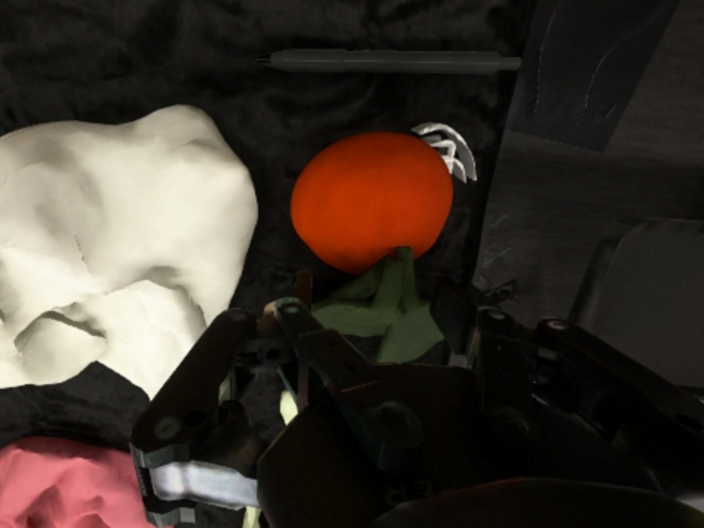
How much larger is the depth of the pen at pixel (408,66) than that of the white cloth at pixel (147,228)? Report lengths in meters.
0.031 m
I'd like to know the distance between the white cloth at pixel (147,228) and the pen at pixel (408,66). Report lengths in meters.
0.160 m
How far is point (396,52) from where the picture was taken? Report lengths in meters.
0.180 m
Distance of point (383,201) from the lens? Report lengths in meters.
0.149 m
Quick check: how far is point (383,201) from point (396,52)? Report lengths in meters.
0.090 m
